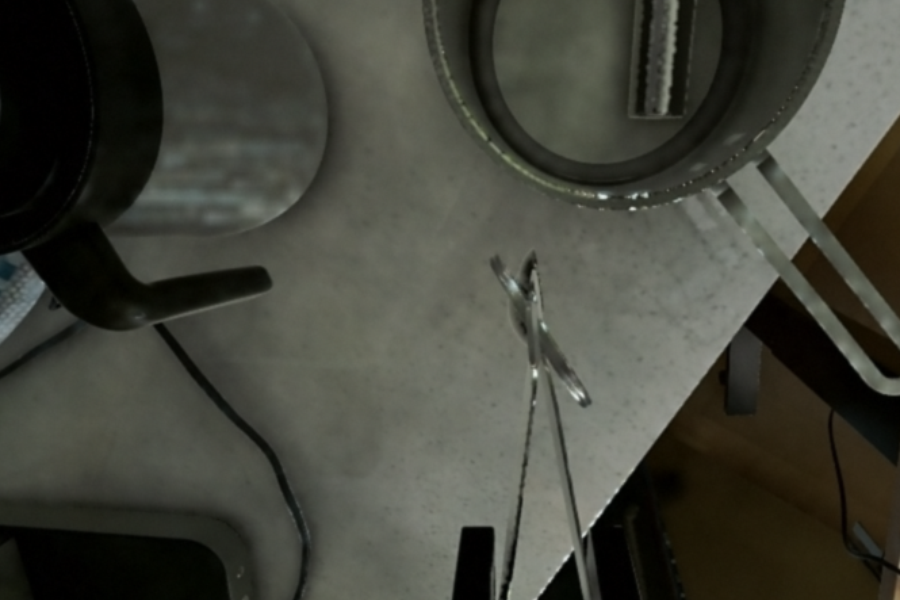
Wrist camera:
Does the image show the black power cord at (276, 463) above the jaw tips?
yes

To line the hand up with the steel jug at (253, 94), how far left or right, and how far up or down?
13.4 centimeters left / 10.3 centimeters up

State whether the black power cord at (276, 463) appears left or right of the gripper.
left

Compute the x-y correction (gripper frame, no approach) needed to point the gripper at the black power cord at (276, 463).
18.3 centimeters left / 14.9 centimeters down

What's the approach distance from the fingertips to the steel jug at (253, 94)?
about 19.0 centimeters

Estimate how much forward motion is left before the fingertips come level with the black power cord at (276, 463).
about 24.1 centimeters

